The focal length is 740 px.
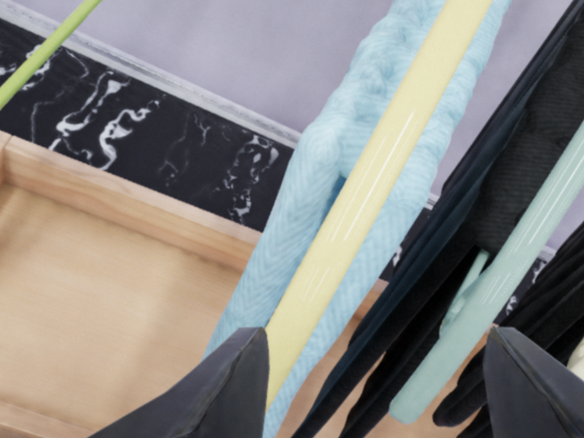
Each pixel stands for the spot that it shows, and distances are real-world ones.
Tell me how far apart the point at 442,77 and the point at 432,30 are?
1.4 centimetres

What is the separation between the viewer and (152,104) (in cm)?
79.7

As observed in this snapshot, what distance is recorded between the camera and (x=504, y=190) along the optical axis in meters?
0.313

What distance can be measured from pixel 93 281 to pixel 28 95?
222 millimetres

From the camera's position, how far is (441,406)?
0.438 metres

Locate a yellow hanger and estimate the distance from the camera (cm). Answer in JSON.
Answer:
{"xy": [429, 61], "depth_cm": 19.4}

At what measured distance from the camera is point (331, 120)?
0.259 metres

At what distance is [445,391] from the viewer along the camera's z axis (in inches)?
26.93

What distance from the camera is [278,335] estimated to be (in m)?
0.189

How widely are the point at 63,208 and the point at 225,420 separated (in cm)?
60.5

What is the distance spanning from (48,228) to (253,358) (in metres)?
0.572

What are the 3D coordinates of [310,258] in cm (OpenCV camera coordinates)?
(0.5, 1.0, 18.7)

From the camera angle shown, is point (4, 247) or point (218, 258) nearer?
point (4, 247)

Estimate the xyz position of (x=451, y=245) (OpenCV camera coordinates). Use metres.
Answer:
(0.068, 0.011, 0.309)

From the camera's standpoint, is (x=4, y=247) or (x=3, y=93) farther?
(x=4, y=247)

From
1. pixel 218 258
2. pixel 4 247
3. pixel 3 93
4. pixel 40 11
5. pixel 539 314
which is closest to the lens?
pixel 3 93

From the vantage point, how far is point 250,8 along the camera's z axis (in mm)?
774

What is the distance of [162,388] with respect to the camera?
1.996 ft
